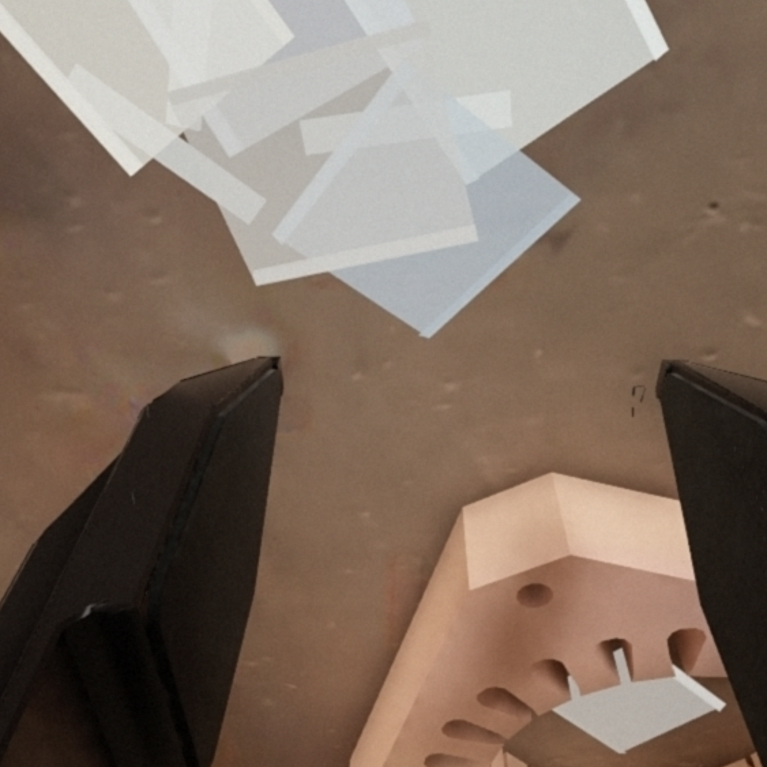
The left/right gap between the gripper fingers and point column 647, row 510 measures 4 cm to the right.
The approach-axis offset between the TCP and the insulator sheet at column 358, row 173 is 2 cm.
To center on the insulator sheet at column 358, row 173, the arm must translate left.
